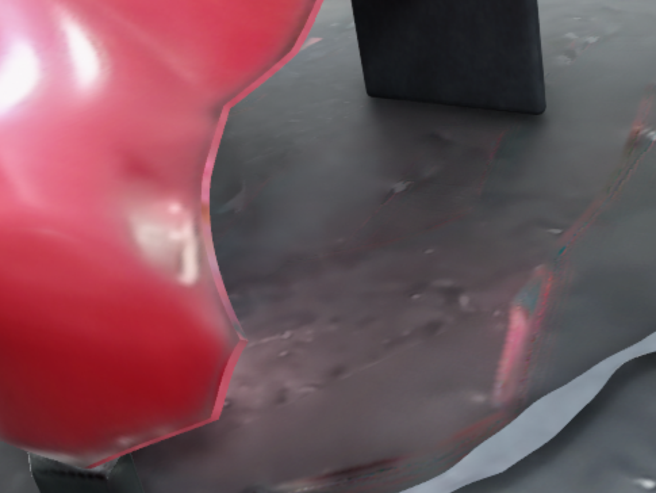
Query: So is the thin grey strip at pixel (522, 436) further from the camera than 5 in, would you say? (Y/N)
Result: Y
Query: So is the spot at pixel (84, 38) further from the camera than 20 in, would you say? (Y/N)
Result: N
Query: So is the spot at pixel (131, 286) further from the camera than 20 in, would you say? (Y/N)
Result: N
